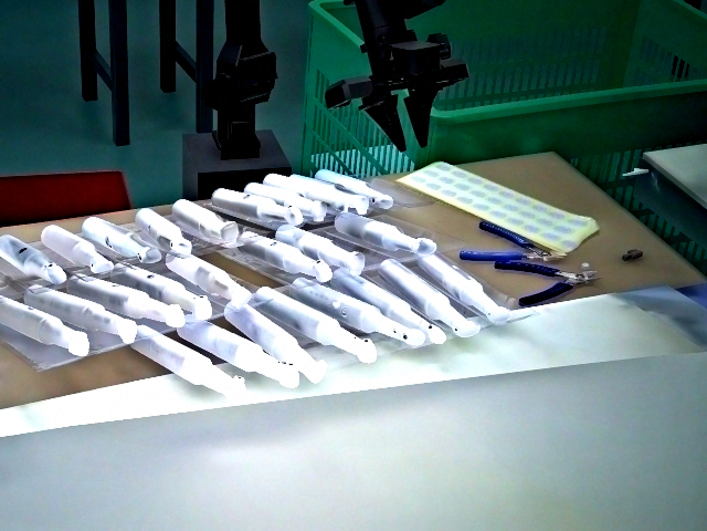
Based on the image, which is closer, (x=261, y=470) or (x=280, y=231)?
(x=261, y=470)

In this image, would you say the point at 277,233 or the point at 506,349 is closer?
the point at 506,349

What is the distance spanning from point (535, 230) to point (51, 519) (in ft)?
2.936

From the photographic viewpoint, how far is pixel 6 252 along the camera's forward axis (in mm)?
1615

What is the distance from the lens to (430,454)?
4.092 feet

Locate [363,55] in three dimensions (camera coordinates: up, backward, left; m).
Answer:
(0.347, -2.194, -0.017)

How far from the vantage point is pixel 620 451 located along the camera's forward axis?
4.160ft

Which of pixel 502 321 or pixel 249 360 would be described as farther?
pixel 502 321

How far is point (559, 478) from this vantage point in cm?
122.7

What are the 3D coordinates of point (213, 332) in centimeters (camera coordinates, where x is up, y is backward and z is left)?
(-7.4, -147.6, 15.6)

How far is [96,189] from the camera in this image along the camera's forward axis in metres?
2.496

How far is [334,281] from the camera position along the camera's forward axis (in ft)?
5.327

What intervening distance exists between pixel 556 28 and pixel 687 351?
123.7cm

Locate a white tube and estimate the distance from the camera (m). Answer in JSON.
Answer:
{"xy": [410, 289], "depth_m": 1.594}

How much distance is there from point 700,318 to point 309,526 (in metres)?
0.688

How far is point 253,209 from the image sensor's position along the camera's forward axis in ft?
5.620

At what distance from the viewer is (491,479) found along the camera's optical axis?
48.00 inches

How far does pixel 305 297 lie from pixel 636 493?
515 mm

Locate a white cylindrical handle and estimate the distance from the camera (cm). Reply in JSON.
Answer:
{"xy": [83, 254], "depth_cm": 156.4}
